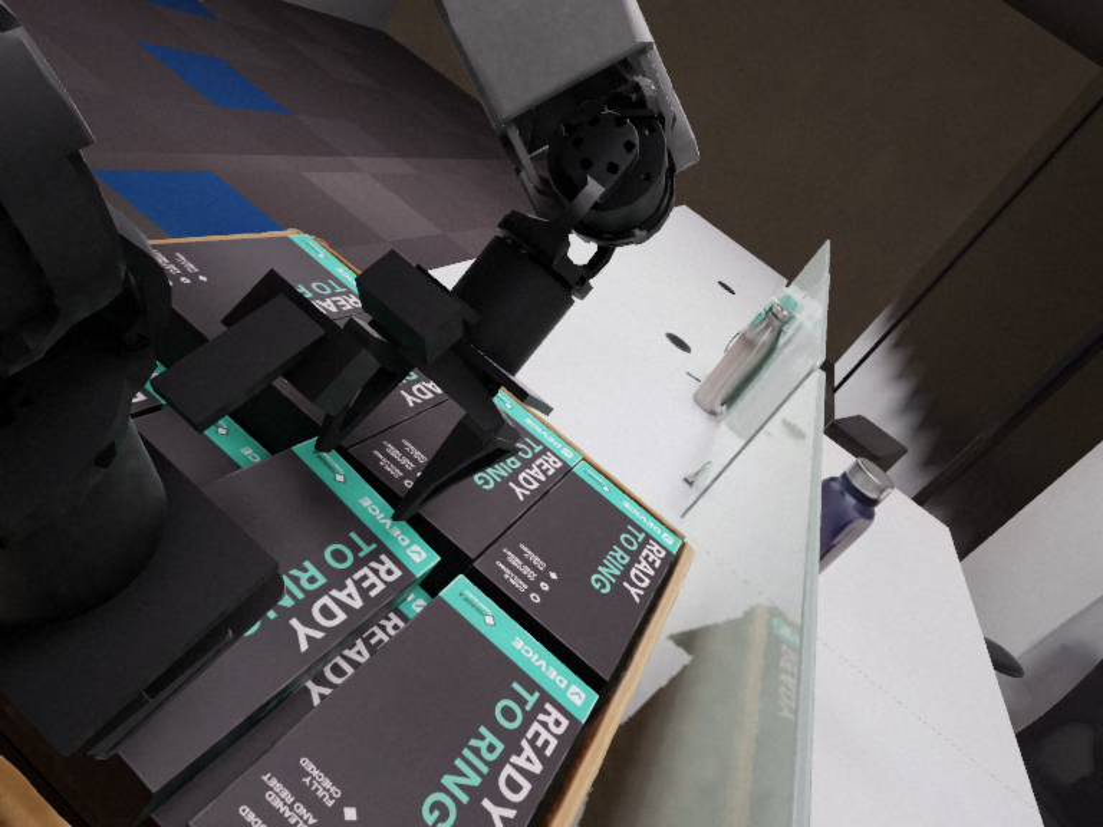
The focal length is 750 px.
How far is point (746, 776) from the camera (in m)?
0.339
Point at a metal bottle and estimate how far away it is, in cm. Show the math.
Position in the image: (725, 385)
Opposite edges: (704, 411), (787, 308)
Span in pixels = sqrt((787 - 704)^2 + (411 - 308)^2) = 132 px
True span ≈ 25.5 cm
Depth = focal length * true span / span in pixels = 750 * 25.5 / 132 = 144.9 cm
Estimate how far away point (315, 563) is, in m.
0.383
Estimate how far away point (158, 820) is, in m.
0.298
